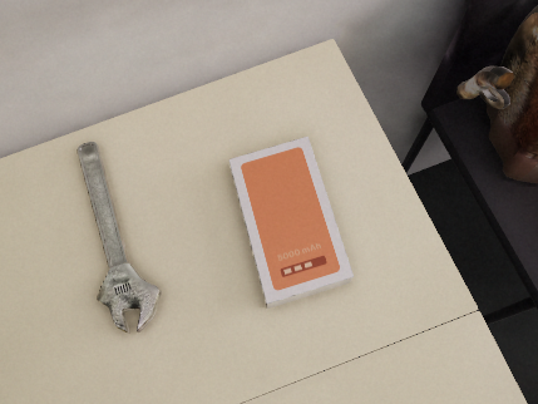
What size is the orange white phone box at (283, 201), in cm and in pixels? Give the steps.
Physical size ~ 18.3 cm
Edge pixels: (267, 148), (311, 294)
Apparent size = sqrt((311 - 267)**2 + (294 - 148)**2) = 152 px
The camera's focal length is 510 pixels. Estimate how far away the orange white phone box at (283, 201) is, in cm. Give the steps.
Depth = focal length * physical size / apparent size = 510 * 18.3 / 152 = 61.4 cm
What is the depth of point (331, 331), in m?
0.574
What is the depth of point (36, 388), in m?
0.568
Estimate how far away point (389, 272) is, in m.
0.593
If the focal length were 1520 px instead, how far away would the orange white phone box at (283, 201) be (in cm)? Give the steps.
Depth = focal length * physical size / apparent size = 1520 * 18.3 / 152 = 183.0 cm
